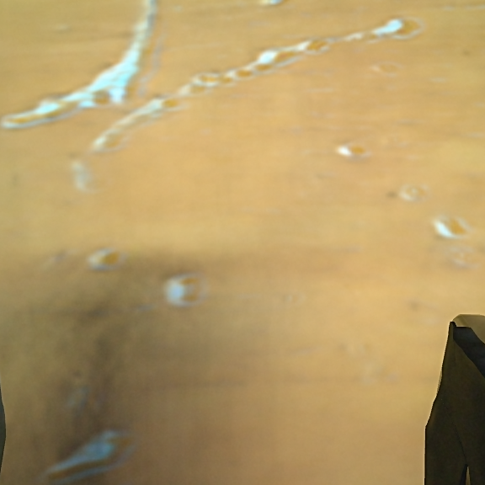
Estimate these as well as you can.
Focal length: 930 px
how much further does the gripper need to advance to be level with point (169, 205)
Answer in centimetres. 7.3cm
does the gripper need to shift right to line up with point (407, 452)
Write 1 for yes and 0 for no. 1
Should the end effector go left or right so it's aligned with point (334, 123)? Right
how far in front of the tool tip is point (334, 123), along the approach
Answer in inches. 3.5in
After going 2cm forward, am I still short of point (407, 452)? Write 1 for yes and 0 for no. 1
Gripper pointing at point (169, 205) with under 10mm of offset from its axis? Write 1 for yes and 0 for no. 0
